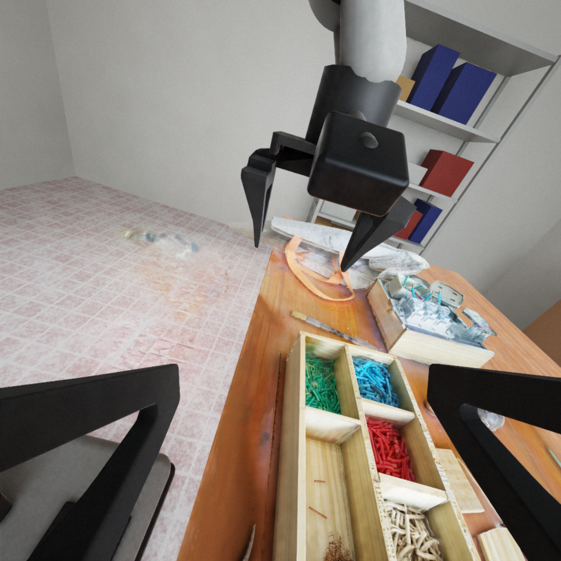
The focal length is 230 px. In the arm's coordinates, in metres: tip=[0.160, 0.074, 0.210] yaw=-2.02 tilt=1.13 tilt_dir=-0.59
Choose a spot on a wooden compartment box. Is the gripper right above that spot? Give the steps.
Wooden compartment box: pixel (333, 437)
Where the gripper would land: (221, 519)
Gap right in the picture: about 0.097 m
Gap up in the picture: about 0.060 m
Picture right, in the arm's axes = (cos(yaw), sin(yaw)) = (cos(-2.02), sin(-2.02)) = (-0.434, -0.901)
Picture up, in the arm's axes = (-sin(yaw), cos(yaw)) = (0.901, -0.434)
Move = gap right * picture right + gap up * picture up = 0.097 * (-0.434, -0.901) + 0.060 * (0.901, -0.434) = (0.012, -0.113) m
Goal = tip + move = (0.160, 0.074) + (0.012, -0.113) = (0.172, -0.039) m
Distance to move = sqrt(0.012^2 + (-0.113)^2) = 0.114 m
Lined up (within 0.02 m)? 0.114 >= 0.02, so no
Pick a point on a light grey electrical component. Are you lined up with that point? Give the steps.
Light grey electrical component: pixel (411, 314)
Where the gripper would land: (221, 519)
Gap right in the picture: about 0.255 m
Gap up in the picture: about 0.247 m
Picture right, in the arm's axes = (cos(yaw), sin(yaw)) = (cos(-2.02), sin(-2.02)) = (-0.434, -0.901)
Picture up, in the arm's axes = (-sin(yaw), cos(yaw)) = (0.901, -0.434)
Move = gap right * picture right + gap up * picture up = 0.255 * (-0.434, -0.901) + 0.247 * (0.901, -0.434) = (0.112, -0.337) m
Goal = tip + move = (0.160, 0.074) + (0.112, -0.337) = (0.272, -0.263) m
Distance to move = sqrt(0.112^2 + (-0.337)^2) = 0.355 m
Lined up (within 0.02 m)? 0.355 >= 0.02, so no
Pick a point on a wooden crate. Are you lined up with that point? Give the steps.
Wooden crate: pixel (421, 353)
Where the gripper would land: (221, 519)
Gap right in the picture: about 0.292 m
Gap up in the picture: about 0.214 m
Picture right, in the arm's axes = (cos(yaw), sin(yaw)) = (cos(-2.02), sin(-2.02)) = (-0.434, -0.901)
Picture up, in the arm's axes = (-sin(yaw), cos(yaw)) = (0.901, -0.434)
Move = gap right * picture right + gap up * picture up = 0.292 * (-0.434, -0.901) + 0.214 * (0.901, -0.434) = (0.066, -0.356) m
Goal = tip + move = (0.160, 0.074) + (0.066, -0.356) = (0.226, -0.282) m
Distance to move = sqrt(0.066^2 + (-0.356)^2) = 0.362 m
Lined up (within 0.02 m)? 0.362 >= 0.02, so no
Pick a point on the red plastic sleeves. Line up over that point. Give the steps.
Red plastic sleeves: pixel (391, 465)
Where the gripper would land: (221, 519)
Gap right in the picture: about 0.151 m
Gap up in the picture: about 0.039 m
Picture right, in the arm's axes = (cos(yaw), sin(yaw)) = (cos(-2.02), sin(-2.02)) = (-0.434, -0.901)
Picture up, in the arm's axes = (-sin(yaw), cos(yaw)) = (0.901, -0.434)
Move = gap right * picture right + gap up * picture up = 0.151 * (-0.434, -0.901) + 0.039 * (0.901, -0.434) = (-0.030, -0.153) m
Goal = tip + move = (0.160, 0.074) + (-0.030, -0.153) = (0.130, -0.079) m
Distance to move = sqrt((-0.030)^2 + (-0.153)^2) = 0.156 m
Already lined up (within 0.02 m)? 0.156 >= 0.02, so no
